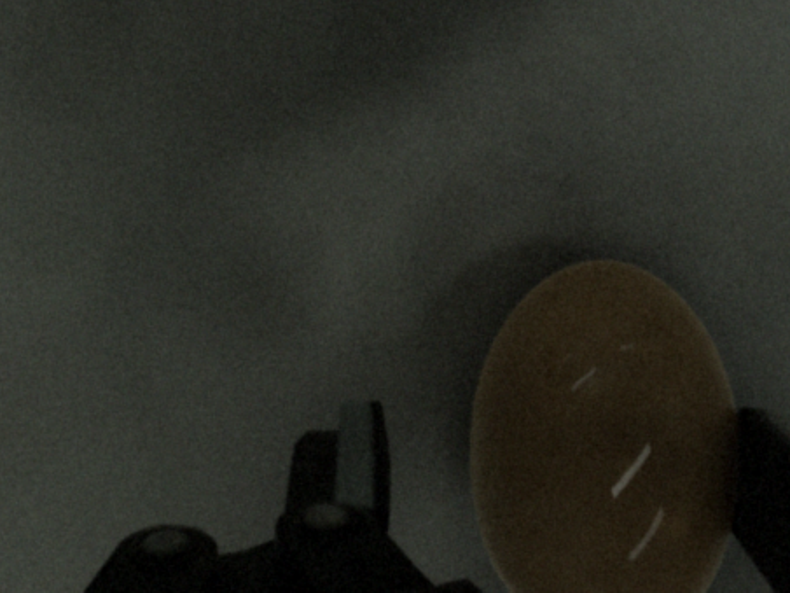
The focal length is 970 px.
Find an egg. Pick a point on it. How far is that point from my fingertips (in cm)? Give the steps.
Where the fingertips would meet: at (548, 443), depth ≈ 16.7 cm
Egg: at (605, 466), depth ≈ 14.6 cm
Forward = object depth - fingertip depth = 14.6 - 16.7 = -2.1 cm
Right of the fingertips ≈ 0.4 cm
Down from the fingertips ≈ -0.1 cm
Straight-line distance = sqrt(forward^2 + right^2 + down^2) = sqrt((-2.1)^2 + 0.4^2 + (-0.1)^2) = 2.1 cm
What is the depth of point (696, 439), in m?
0.147
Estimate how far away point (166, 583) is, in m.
0.103
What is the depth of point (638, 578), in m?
0.149
